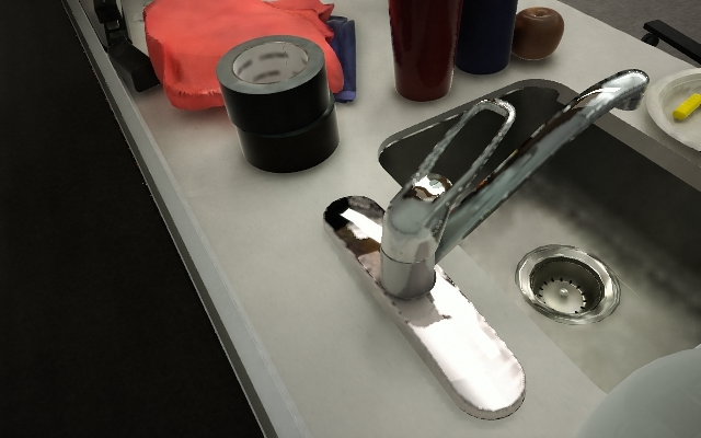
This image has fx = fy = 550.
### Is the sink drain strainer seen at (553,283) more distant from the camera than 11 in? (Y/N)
Y

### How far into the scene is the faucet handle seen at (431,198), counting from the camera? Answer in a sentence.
It's 15.8 in away.

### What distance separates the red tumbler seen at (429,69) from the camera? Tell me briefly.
Maybe 25.1 in.

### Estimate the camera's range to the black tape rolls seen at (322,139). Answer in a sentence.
It's 23.2 in away.

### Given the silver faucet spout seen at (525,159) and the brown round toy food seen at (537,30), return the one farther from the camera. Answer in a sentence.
That would be the brown round toy food.

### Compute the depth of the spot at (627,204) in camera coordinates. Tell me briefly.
26.4 in or so.

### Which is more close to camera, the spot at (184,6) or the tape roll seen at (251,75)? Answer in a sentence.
The tape roll seen at (251,75) is in front.

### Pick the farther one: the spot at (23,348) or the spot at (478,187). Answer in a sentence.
My answer is the spot at (23,348).

